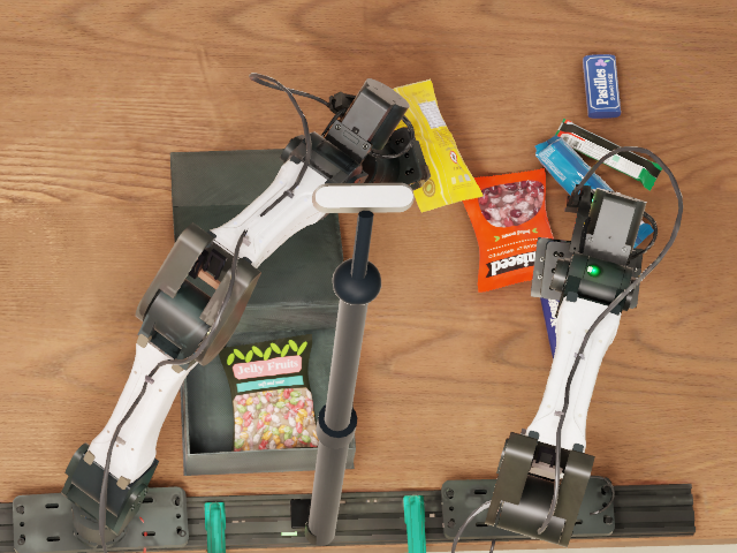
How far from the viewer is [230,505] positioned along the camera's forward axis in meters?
3.377

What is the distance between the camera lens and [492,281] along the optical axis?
3.495 m

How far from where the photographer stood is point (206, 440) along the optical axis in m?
3.416

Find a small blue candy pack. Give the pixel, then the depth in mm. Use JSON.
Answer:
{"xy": [608, 107], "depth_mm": 3594}

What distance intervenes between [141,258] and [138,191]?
88 mm

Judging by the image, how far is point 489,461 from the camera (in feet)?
11.266

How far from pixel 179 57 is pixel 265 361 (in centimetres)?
42.0

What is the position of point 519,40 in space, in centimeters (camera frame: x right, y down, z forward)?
(19.1, -29.8, 364.4)

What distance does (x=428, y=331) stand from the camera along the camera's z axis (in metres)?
3.490

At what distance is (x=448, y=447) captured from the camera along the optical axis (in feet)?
11.275

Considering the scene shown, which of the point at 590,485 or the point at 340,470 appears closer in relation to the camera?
the point at 340,470

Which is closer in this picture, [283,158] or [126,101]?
[283,158]

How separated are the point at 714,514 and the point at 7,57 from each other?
1.036 m

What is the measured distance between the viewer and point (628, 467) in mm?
3444

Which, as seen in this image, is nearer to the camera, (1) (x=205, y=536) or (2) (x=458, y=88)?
(1) (x=205, y=536)

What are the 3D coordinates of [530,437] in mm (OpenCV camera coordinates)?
(166, 165, 2956)

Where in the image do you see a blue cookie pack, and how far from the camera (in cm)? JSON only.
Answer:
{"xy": [563, 154], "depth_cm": 354.6}

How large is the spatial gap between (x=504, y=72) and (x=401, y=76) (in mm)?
131

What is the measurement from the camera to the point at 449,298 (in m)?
3.507
